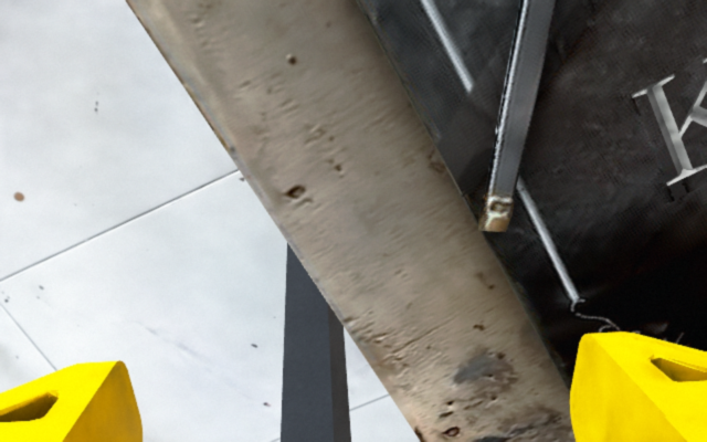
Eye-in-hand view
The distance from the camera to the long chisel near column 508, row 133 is 229 mm.
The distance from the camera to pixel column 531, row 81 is 222 mm.
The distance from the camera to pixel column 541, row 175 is 239 mm.
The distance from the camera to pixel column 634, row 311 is 264 mm.
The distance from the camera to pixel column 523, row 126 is 228 mm.
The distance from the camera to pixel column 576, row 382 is 98 mm.
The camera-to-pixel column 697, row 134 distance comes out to 236 mm.
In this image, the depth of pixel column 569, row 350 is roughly 271 mm.
